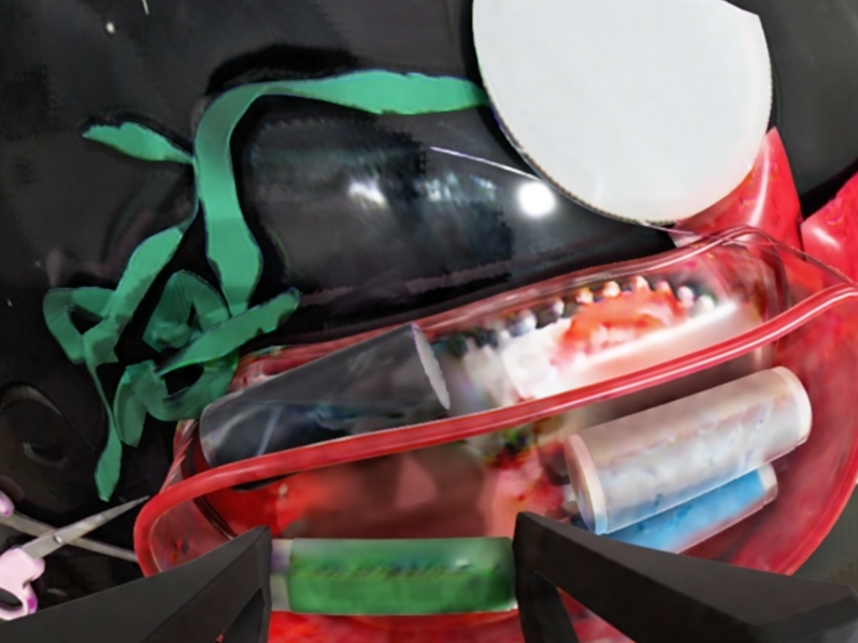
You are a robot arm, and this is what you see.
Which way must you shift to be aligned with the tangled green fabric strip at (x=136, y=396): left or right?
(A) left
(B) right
(A)
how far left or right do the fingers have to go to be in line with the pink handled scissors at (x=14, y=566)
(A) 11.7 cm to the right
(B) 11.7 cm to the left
(B)
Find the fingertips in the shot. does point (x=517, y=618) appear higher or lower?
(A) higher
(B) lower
(B)
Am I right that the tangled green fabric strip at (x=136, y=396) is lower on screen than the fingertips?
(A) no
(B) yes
(A)
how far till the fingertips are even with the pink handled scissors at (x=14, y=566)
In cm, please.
2.1 cm
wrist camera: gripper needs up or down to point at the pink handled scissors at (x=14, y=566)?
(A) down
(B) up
(A)
